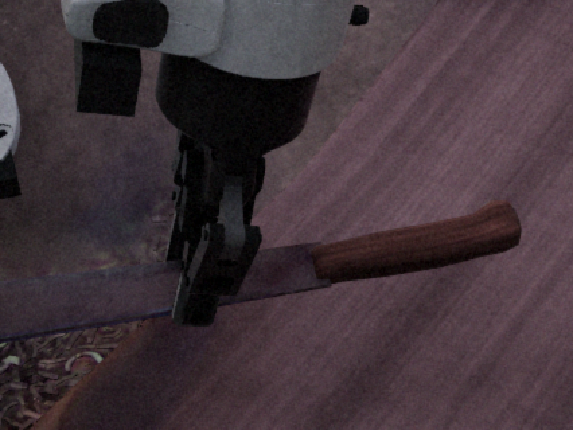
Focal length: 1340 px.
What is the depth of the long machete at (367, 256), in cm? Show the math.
Physical span ≈ 2.4 cm
Edge pixels: (363, 235), (372, 278)
Apparent span = √((372 − 363)² + (278 − 235)²) = 44 px
Distance = focal length × physical span ÷ apparent span = 1340 × 2.4 ÷ 44 = 73.1 cm
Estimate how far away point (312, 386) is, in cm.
74.3
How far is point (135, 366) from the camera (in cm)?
75.7
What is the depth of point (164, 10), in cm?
57.0
